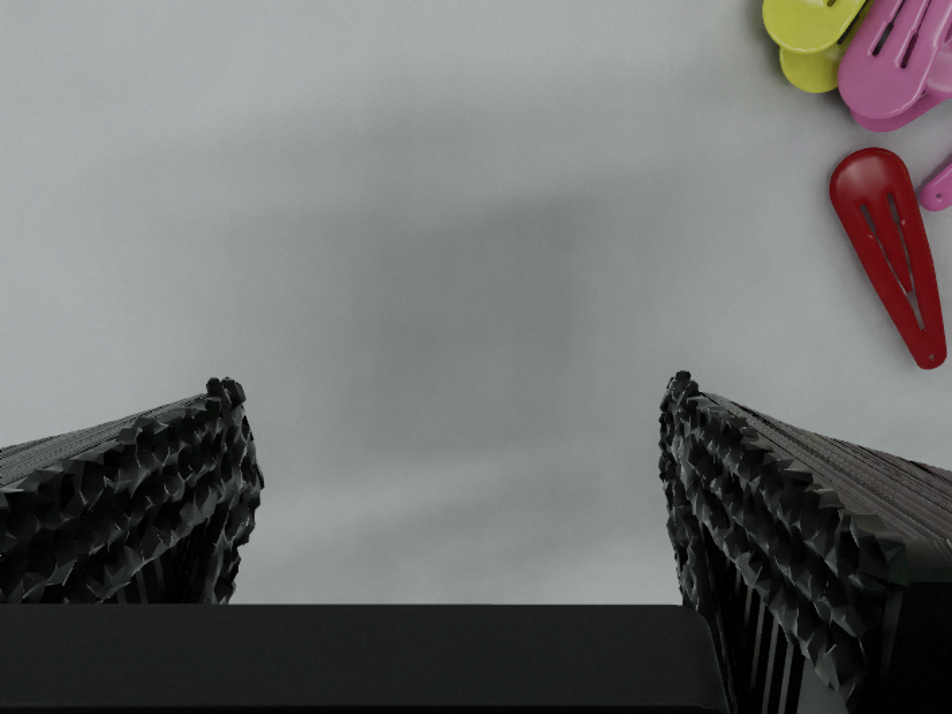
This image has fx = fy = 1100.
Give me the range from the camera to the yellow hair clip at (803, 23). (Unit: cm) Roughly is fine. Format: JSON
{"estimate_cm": 17}

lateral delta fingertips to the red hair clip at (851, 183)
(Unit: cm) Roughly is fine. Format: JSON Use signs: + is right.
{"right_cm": 6}

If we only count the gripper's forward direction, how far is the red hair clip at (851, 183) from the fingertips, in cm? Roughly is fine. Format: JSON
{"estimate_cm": 5}

